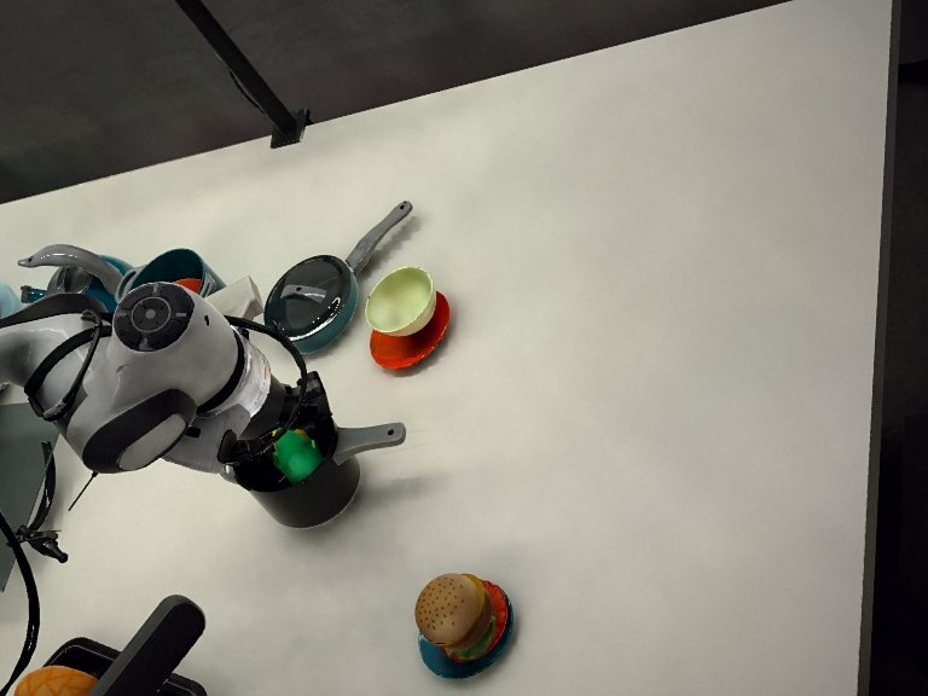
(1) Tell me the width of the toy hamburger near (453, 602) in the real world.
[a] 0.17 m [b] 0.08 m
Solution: [b] 0.08 m
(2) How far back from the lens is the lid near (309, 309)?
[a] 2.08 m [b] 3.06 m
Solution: [a] 2.08 m
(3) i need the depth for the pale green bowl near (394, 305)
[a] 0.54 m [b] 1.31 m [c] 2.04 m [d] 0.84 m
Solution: [c] 2.04 m
